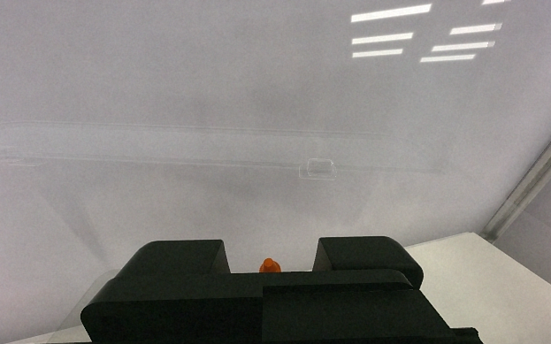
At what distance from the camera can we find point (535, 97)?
33.4cm

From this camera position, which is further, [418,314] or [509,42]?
[509,42]

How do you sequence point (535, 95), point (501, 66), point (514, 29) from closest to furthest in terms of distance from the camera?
point (514, 29) → point (501, 66) → point (535, 95)

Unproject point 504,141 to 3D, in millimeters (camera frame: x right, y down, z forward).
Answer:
(434, -58, 373)

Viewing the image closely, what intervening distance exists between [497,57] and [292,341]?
17.20 inches

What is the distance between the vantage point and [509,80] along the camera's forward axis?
0.991 ft

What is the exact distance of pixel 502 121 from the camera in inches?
13.52

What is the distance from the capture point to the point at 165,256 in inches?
1.69

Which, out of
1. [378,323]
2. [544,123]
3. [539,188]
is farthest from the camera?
[539,188]

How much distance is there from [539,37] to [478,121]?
121 mm

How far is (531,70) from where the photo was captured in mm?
302

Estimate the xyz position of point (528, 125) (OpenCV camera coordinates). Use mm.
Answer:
(470, -88, 366)

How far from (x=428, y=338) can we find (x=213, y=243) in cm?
4.2

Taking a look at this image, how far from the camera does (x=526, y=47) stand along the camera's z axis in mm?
279

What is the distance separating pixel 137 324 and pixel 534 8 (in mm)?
481

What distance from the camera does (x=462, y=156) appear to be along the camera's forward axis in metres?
0.363

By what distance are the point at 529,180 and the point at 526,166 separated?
31mm

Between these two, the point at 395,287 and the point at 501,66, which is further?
the point at 501,66

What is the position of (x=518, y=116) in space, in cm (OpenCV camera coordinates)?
(42.9, -9.9, 34.7)

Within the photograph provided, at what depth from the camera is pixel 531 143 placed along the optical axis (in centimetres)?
39.7

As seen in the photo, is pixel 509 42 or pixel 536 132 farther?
pixel 536 132

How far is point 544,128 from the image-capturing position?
383 mm

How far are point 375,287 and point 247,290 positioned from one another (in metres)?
0.024
